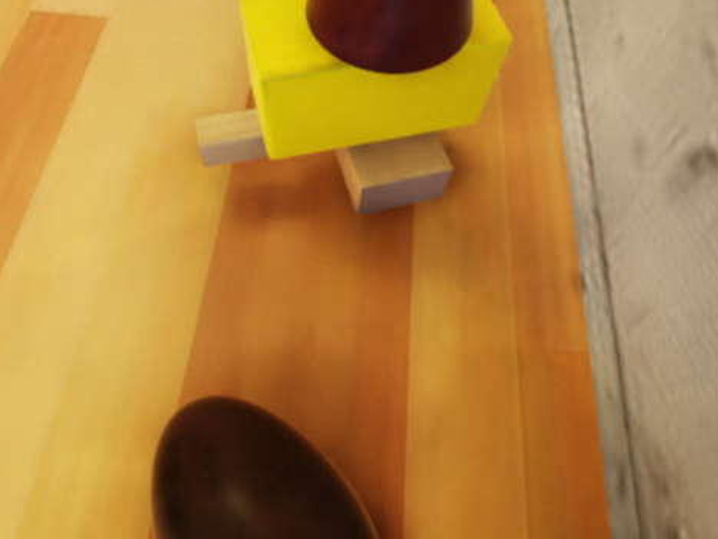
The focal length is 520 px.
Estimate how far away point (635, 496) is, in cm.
11.6
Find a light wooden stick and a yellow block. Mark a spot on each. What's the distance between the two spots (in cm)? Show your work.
Light wooden stick: at (240, 133), depth: about 14.2 cm
Yellow block: at (317, 113), depth: about 12.5 cm
Offset in the image plane: about 2.1 cm
Depth offset = 14.2 - 12.5 = 1.7 cm
Distance = sqrt(offset in the image plane^2 + depth offset^2) = sqrt(2.1^2 + 1.7^2) = 2.7 cm
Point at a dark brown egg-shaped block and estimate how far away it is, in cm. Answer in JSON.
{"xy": [261, 510], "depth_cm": 8.9}
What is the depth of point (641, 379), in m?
0.12
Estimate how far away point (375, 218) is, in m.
0.16
